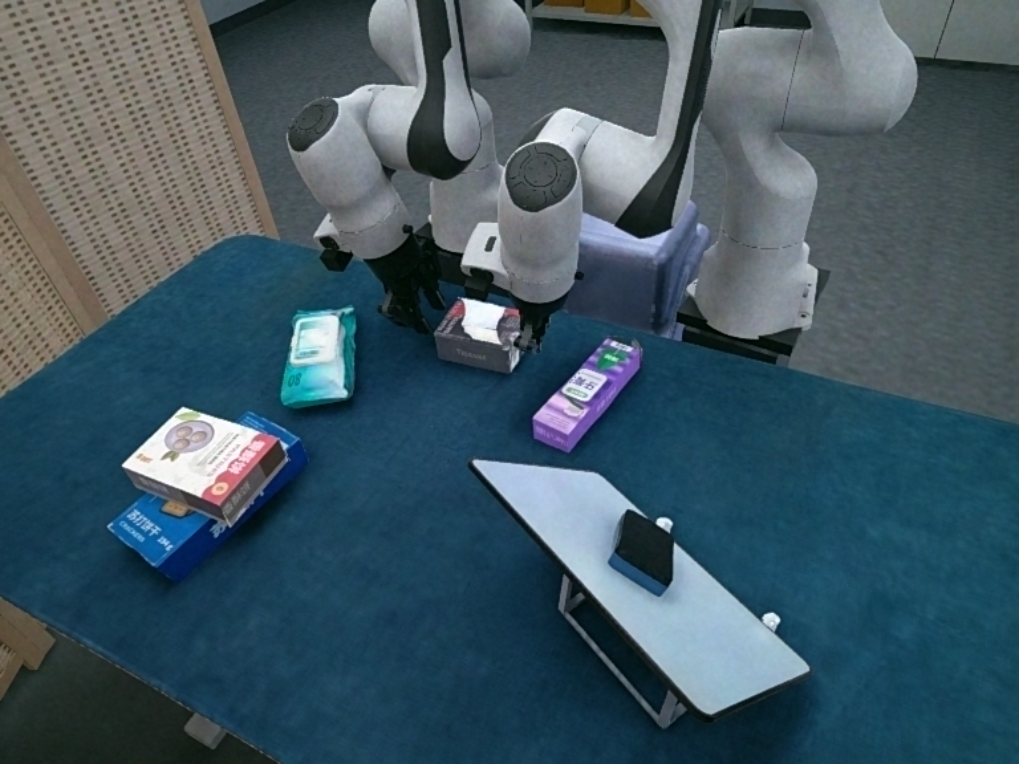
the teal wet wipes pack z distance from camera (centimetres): 97.7
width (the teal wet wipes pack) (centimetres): 9.4
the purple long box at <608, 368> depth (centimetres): 94.6
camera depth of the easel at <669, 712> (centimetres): 61.9
